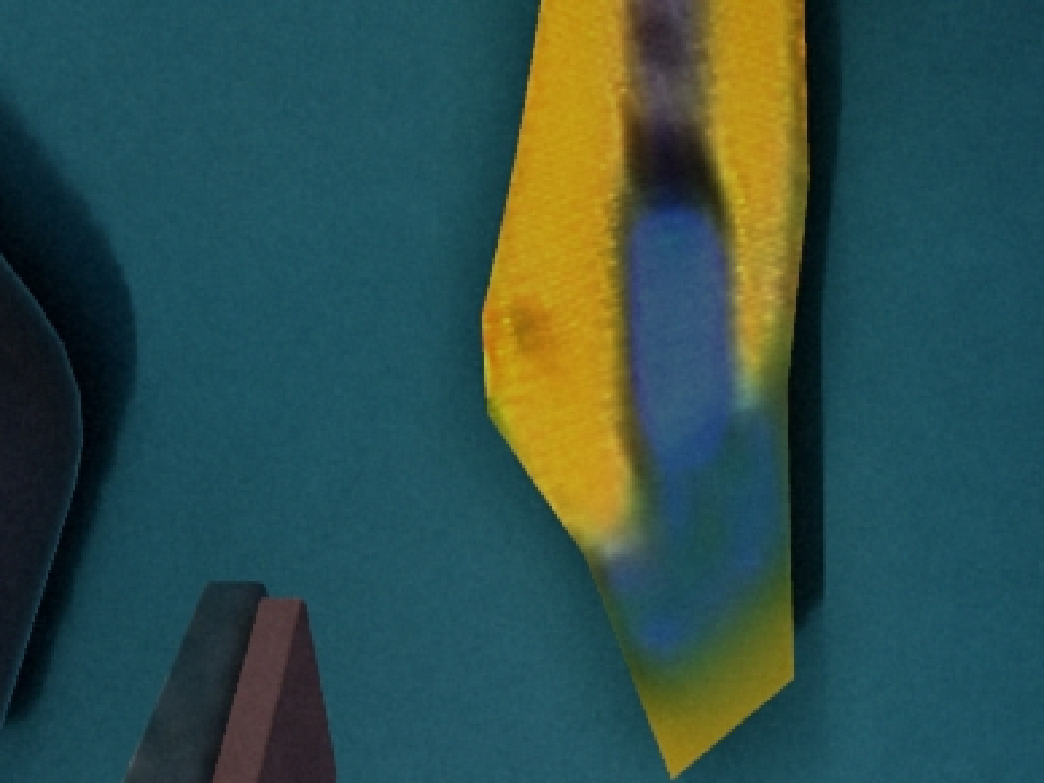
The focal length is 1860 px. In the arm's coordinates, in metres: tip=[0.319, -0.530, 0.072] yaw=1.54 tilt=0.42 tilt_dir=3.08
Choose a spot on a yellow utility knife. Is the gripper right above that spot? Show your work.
Yellow utility knife: at (668, 20)
Where the gripper would land: (693, 426)
Gap right in the image ≈ -0.002 m
Gap up in the image ≈ 0.046 m
Image right, in the arm's axes = (cos(yaw), sin(yaw)) = (cos(1.54), sin(1.54)) = (0.031, 1.000)
Image up, in the arm's axes = (-sin(yaw), cos(yaw)) = (-1.000, 0.031)
Move = gap right * image right + gap up * image up = -0.002 * (0.031, 1.000) + 0.046 * (-1.000, 0.031) = (-0.046, -0.001) m
Target = tip + move = (0.319, -0.530) + (-0.046, -0.001) = (0.273, -0.531) m
Length of the move = sqrt((-0.046)^2 + (-0.001)^2) = 0.046 m
Lined up (within 0.02 m)? 0.046 >= 0.02, so no
